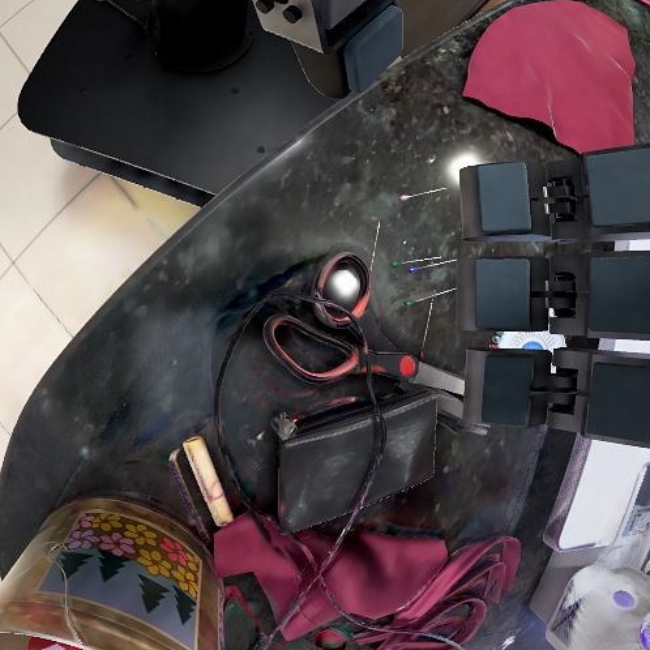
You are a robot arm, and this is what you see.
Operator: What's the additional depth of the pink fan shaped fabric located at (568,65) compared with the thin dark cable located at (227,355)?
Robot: 4.7 centimeters
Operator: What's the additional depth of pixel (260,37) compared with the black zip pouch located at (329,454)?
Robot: 40.7 centimeters
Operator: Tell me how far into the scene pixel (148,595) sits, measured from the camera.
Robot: 17.0 centimeters
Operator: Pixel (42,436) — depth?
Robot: 23.4 centimeters
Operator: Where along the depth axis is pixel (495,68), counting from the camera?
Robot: 28.2 centimeters
